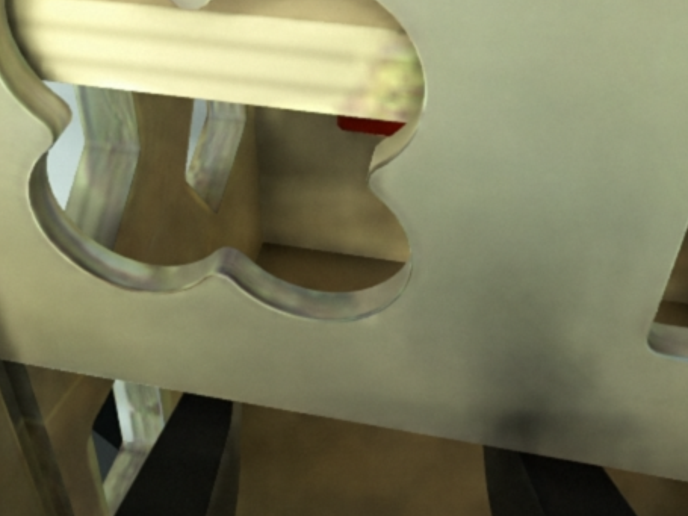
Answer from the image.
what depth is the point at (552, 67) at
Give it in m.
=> 0.068 m
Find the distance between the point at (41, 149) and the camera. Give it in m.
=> 0.084 m
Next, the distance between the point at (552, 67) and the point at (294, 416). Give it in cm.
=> 14.7 cm
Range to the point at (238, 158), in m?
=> 0.207 m
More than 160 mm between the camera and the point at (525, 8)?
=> no
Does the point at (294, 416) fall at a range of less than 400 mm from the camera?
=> yes
